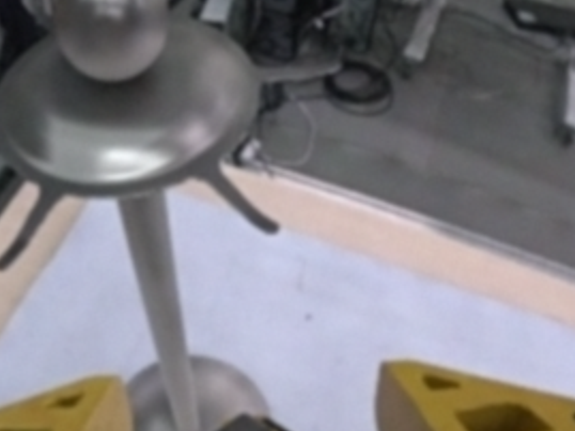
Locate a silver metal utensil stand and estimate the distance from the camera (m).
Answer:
[63,114], 0.151 m

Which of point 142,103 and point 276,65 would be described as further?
point 276,65

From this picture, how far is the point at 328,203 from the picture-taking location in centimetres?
67.9

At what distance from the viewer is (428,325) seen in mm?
571

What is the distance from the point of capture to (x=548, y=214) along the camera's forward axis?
1.544m

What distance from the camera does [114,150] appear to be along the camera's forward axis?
0.487 feet

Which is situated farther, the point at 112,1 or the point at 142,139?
the point at 142,139

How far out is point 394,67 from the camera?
185.9cm

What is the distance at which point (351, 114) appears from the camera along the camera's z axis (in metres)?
1.696

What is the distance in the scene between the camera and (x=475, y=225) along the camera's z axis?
1.490 metres

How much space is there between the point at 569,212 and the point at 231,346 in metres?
1.359

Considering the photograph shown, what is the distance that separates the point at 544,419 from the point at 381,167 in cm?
153.4

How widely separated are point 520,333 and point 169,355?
41.3 cm

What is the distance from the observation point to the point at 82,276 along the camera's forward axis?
566mm

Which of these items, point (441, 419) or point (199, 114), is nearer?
point (441, 419)

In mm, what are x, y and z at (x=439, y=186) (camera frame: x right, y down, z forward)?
(420, -83, 1557)

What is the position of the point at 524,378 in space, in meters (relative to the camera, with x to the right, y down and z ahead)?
(0.247, 0.163, 0.543)

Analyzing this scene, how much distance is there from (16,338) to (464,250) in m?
0.505
